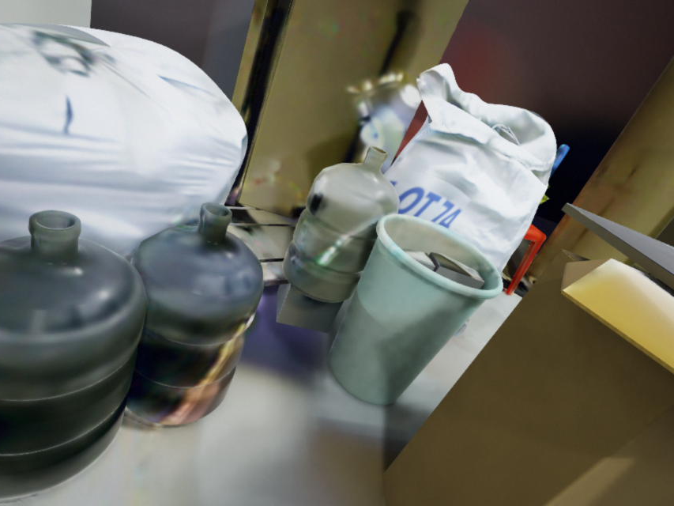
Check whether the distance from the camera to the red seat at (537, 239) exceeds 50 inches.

Yes.

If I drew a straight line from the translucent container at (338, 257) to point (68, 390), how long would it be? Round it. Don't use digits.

Twenty-seven inches.

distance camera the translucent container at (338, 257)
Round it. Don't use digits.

Forty-two inches.

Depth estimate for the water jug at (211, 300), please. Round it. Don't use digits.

Twenty-six inches.

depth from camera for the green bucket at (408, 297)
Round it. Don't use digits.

Thirty-five inches.

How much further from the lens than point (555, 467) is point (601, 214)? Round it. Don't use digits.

Fifty-five inches.

